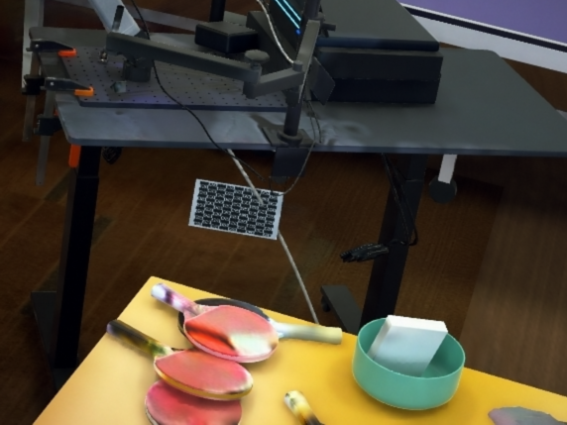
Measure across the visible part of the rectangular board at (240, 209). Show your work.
True span ≈ 22.6 cm
Opposite edges: (192, 201), (280, 216)
Apparent span = sqrt((280 - 192)^2 + (216 - 201)^2) = 89 px
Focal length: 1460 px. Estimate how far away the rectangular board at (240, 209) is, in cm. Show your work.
Depth = focal length * true span / apparent span = 1460 * 22.6 / 89 = 370.7 cm
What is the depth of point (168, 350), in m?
2.257
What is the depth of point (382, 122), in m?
3.221
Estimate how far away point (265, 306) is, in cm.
394.1
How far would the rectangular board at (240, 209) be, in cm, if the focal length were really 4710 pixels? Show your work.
Depth = focal length * true span / apparent span = 4710 * 22.6 / 89 = 1196.0 cm
